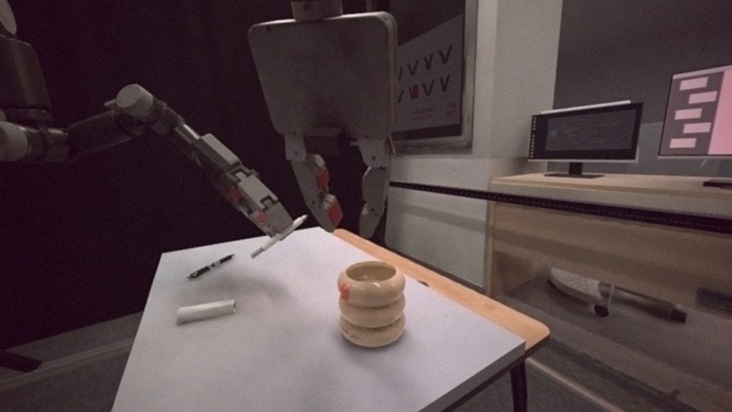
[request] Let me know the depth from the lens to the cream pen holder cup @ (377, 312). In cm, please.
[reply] 38.6 centimetres
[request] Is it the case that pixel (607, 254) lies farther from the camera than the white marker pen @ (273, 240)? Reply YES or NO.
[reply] YES
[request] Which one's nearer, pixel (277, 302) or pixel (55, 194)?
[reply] Pixel (277, 302)
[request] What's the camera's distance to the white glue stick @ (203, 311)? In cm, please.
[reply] 48.4 centimetres
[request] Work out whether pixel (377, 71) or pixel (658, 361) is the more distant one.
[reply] Pixel (658, 361)
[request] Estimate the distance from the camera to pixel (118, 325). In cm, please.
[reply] 152.5 centimetres
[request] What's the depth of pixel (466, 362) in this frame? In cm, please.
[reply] 37.1 centimetres
